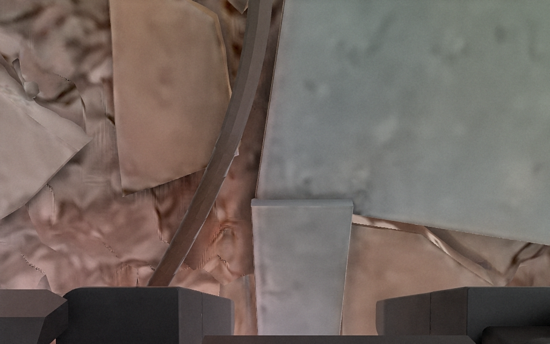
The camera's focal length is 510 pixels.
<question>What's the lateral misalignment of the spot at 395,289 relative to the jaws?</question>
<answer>The left/right gap between the gripper fingers and the spot at 395,289 measures 3.7 centimetres right.</answer>
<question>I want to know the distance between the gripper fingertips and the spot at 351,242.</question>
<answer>The spot at 351,242 lies roughly 3.1 centimetres from the fingertips.</answer>
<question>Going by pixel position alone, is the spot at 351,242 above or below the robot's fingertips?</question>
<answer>In the photo, the spot at 351,242 is above the robot's fingertips.</answer>
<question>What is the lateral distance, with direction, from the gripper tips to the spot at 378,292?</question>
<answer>The left/right gap between the gripper fingers and the spot at 378,292 measures 3.0 centimetres right.</answer>
